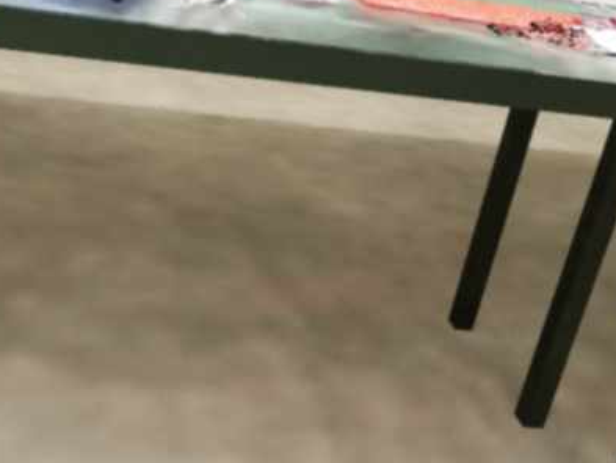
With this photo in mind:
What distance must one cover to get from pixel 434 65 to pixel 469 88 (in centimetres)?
4.5

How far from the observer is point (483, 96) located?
36.19 inches

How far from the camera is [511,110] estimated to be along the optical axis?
5.993ft

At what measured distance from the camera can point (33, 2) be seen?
0.797 m

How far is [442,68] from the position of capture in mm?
896

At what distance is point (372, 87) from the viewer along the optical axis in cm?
88.7

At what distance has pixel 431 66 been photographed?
892mm

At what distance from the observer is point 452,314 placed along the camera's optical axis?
201.0 cm

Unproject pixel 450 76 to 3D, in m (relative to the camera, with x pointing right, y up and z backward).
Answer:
(0.136, 0.150, -0.901)

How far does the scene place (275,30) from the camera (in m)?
0.871

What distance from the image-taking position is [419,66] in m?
0.889

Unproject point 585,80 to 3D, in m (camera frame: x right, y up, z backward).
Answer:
(0.271, 0.149, -0.938)

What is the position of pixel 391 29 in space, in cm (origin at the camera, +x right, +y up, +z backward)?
(8.7, 21.3, -97.9)
